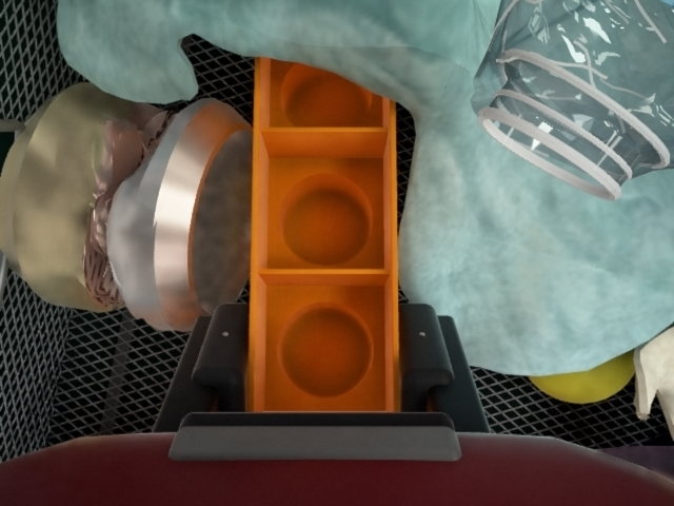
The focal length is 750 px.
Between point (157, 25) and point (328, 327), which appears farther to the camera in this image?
point (328, 327)

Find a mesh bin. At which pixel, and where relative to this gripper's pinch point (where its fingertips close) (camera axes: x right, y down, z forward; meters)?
(124, 342), offset (-0.060, 0.008, 0.044)

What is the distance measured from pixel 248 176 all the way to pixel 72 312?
68mm

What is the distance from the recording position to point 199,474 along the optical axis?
0.089 m

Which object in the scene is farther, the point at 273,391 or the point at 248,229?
the point at 248,229

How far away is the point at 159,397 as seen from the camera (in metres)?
0.224

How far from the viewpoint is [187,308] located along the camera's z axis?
17.6cm

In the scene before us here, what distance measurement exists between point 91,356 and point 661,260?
0.526 ft

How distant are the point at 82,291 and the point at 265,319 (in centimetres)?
4.7

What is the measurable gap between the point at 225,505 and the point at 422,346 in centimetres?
7.7

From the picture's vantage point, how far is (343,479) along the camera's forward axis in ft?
0.289

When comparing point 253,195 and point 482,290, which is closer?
point 253,195

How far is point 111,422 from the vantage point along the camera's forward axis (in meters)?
0.225

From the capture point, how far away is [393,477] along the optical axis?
0.291ft

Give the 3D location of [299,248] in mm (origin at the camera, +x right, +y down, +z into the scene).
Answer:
(-10, -1, 195)

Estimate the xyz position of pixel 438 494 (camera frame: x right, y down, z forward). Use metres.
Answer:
(0.012, 0.028, 0.085)

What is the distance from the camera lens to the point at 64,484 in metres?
0.088

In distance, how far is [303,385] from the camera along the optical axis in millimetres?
189
